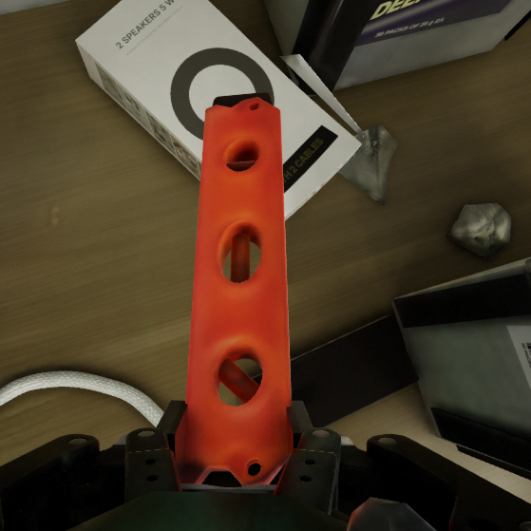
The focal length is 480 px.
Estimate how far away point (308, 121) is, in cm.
41.6
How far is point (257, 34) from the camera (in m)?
0.489
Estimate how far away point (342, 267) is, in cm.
46.1
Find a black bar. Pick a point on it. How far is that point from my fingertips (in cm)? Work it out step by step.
Where the fingertips would meet: pixel (237, 424), depth ≈ 19.0 cm
Black bar: pixel (342, 384), depth ≈ 42.9 cm
Forward = object depth - fingertip depth = 42.9 - 19.0 = 23.9 cm
Right of the fingertips ≈ 8.9 cm
Down from the fingertips ≈ 3.9 cm
Straight-line distance = √(forward² + right² + down²) = √(23.9² + 8.9² + 3.9²) = 25.8 cm
